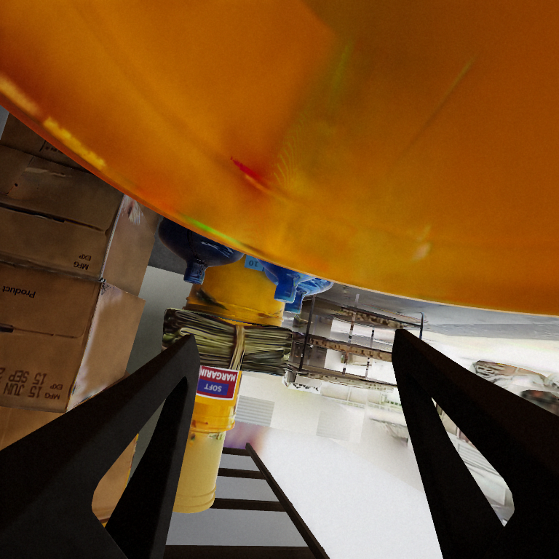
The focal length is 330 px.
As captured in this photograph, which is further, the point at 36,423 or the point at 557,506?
the point at 36,423

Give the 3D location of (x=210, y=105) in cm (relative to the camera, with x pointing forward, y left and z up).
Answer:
(24.3, 5.1, 13.0)

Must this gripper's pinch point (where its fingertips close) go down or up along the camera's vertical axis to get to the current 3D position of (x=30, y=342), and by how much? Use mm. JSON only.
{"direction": "down", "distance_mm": 82}

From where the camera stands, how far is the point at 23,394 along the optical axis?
52.9 cm

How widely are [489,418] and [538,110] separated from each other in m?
0.370

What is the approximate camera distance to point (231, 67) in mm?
256

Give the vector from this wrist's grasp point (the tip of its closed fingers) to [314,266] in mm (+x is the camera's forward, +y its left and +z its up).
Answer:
(195, -29, 36)

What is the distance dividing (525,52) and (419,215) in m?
0.196

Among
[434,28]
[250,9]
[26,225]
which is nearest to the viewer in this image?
[250,9]

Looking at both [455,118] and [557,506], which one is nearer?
[557,506]

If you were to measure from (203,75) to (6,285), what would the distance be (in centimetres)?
53.7

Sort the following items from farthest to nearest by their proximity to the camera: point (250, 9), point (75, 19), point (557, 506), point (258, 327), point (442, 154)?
point (258, 327) > point (442, 154) > point (250, 9) > point (75, 19) > point (557, 506)

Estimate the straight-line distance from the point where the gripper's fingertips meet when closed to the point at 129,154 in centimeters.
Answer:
15.9

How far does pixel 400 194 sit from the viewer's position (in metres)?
0.333

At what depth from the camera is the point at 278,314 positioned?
52.76 inches

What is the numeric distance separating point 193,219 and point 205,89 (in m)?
0.094

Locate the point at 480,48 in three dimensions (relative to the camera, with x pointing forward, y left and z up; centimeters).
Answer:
(34.9, -21.5, 24.7)

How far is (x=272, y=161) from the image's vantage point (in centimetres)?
29.2

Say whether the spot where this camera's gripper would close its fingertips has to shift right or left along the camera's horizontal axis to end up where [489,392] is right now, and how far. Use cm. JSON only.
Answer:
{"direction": "right", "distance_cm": 4.0}

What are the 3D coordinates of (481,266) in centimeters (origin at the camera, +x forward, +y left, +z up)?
(30.7, -19.0, 1.3)

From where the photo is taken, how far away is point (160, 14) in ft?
0.637

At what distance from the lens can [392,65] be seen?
35.8 cm

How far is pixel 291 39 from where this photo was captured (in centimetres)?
30.7

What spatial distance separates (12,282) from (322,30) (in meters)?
0.600

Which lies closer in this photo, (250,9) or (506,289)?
(250,9)

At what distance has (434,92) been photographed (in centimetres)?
35.2

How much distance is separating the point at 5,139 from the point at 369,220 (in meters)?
0.643
